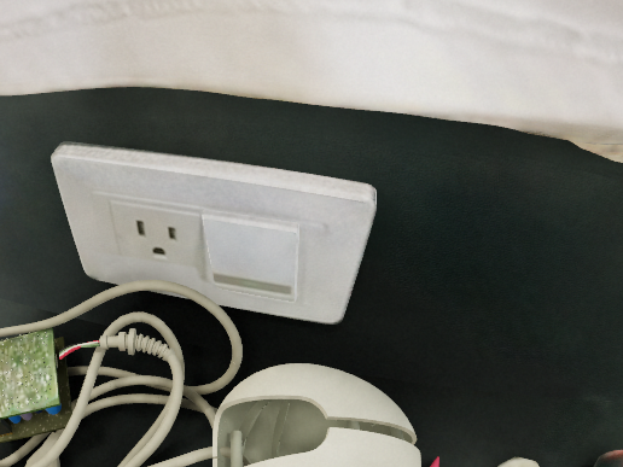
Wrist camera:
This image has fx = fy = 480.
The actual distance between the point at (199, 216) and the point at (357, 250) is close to 5.9 cm.
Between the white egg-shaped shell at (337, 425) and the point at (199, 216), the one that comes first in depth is the point at (199, 216).
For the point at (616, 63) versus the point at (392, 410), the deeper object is the point at (392, 410).
